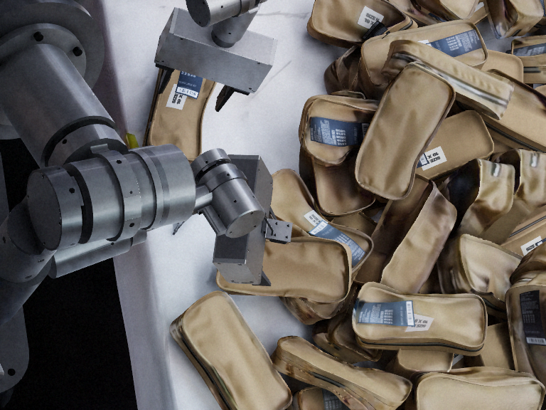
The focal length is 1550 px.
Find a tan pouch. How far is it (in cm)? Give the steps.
Location: (421, 102)
Opposite edges: (372, 192), (431, 70)
Apparent size = sqrt((431 - 372)^2 + (192 - 70)^2) = 136 px
Actual size: about 19.5 cm
Depth = focal length * actual size / apparent size = 1550 * 19.5 / 136 = 222.2 cm
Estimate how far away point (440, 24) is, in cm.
235.2
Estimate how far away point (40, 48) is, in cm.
149.5
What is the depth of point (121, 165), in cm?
138.9
